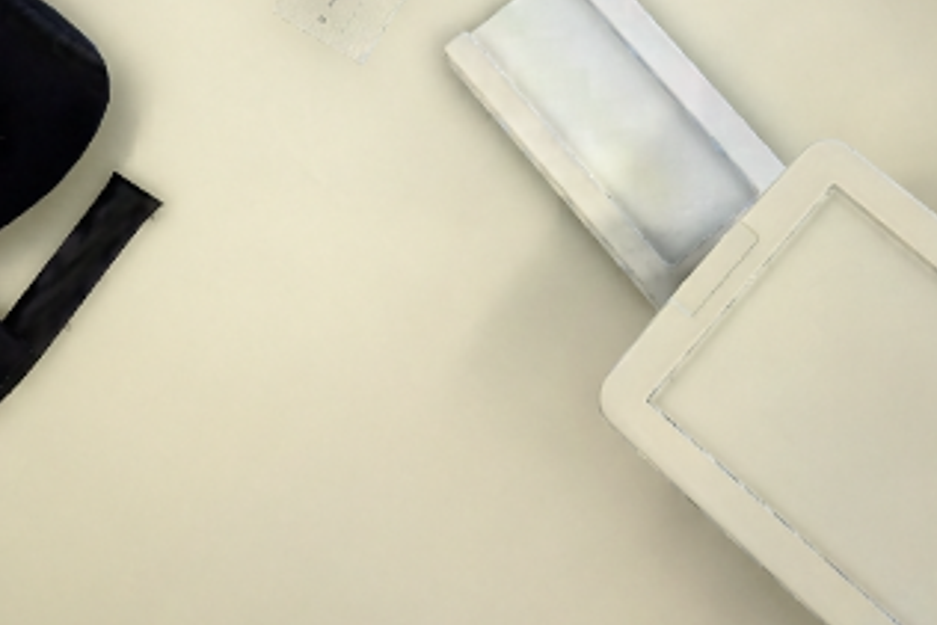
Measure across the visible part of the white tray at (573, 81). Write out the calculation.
Physical span ≈ 11.7 cm
Opposite edges: (548, 180), (690, 60)
Span in pixels = √((690 − 548)² + (180 − 60)²) = 186 px
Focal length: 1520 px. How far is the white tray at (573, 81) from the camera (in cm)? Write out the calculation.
Distance from the camera = focal length × physical span / span in pixels = 1520 × 11.7 / 186 = 95.6 cm
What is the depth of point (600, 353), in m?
0.94
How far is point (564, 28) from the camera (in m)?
0.97
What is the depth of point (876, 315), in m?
0.82
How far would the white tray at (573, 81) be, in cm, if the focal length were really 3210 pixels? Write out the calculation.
Distance from the camera = focal length × physical span / span in pixels = 3210 × 11.7 / 186 = 201.9 cm
